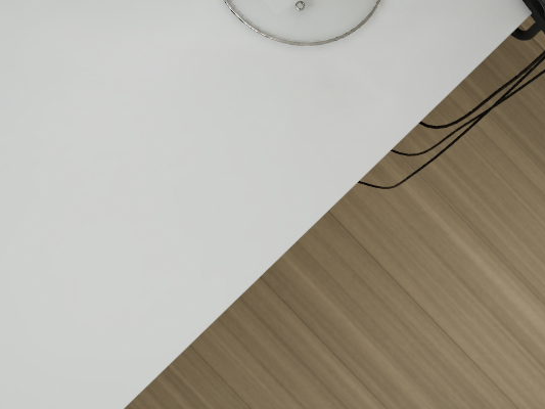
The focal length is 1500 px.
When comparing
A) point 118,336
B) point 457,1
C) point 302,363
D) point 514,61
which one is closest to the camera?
point 118,336

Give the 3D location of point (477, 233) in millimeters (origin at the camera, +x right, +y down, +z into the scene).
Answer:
(320, 46, 2343)

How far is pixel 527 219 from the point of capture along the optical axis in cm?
236.3

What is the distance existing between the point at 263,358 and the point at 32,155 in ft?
2.724

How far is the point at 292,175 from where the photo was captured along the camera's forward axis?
5.037 feet

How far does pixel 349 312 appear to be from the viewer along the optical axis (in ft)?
7.473

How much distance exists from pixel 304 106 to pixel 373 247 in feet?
2.564

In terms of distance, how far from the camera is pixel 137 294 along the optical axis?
1.480 meters

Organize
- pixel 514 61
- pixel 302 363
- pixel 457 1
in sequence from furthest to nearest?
pixel 514 61
pixel 302 363
pixel 457 1

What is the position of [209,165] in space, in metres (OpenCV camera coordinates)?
(-0.064, -0.040, 1.521)

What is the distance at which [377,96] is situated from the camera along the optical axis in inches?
61.83

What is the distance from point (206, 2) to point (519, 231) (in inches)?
37.67

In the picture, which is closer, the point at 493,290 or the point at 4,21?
the point at 4,21

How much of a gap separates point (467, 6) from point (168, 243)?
1.373ft

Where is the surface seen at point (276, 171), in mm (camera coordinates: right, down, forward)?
(4, -34, 1533)

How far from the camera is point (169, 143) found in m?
1.518

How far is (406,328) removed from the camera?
2.290 m

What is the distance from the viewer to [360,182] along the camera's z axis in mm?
2269

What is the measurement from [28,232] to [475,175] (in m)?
1.054

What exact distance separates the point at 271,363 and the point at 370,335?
0.524 ft

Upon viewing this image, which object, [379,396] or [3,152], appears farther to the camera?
[379,396]

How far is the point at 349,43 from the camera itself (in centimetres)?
157.7

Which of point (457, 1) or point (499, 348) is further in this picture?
point (499, 348)
